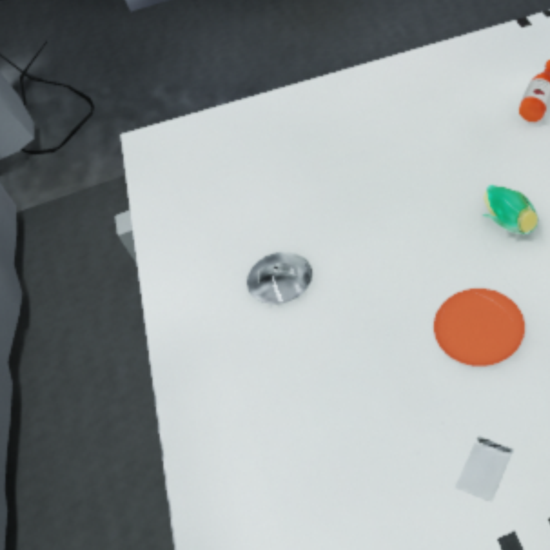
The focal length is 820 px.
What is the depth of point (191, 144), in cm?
112.0
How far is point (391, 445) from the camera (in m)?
0.780
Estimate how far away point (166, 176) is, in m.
1.079
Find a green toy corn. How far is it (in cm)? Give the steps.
Pixel: (509, 204)
Endpoints: (485, 201), (538, 219)
Span in the image = √((538 - 485)² + (219 - 201)²) = 56 px
True span ≈ 6.4 cm
Distance = focal length · true span / span in the image = 820 · 6.4 / 56 = 93.7 cm
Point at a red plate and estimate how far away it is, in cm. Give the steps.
Pixel: (496, 336)
Endpoints: (433, 327), (524, 327)
Span in the image = 524 - 433 = 91 px
True span ≈ 9.4 cm
Distance = focal length · true span / span in the image = 820 · 9.4 / 91 = 84.7 cm
